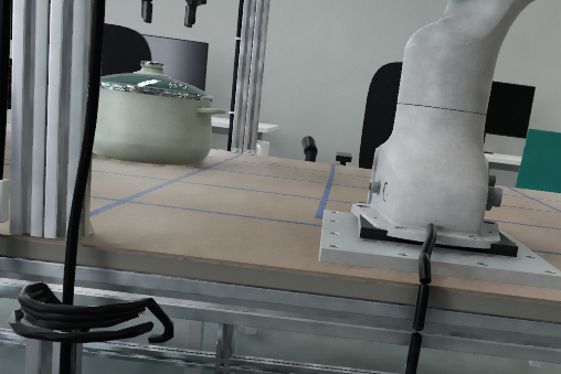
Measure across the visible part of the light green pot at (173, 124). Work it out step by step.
True size: about 13.2 cm
Opposite edges: (155, 164), (163, 94)
Size in the image = sqrt((163 - 155)^2 + (164 - 94)^2) = 70 px
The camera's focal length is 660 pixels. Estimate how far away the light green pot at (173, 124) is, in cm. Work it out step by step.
Depth = focal length * true size / size in the image = 660 * 13.2 / 70 = 124.5 cm
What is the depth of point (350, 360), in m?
2.418
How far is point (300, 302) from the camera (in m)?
0.609
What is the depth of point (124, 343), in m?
1.861
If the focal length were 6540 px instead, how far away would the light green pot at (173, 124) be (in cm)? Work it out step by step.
Depth = focal length * true size / size in the image = 6540 * 13.2 / 70 = 1233.3 cm
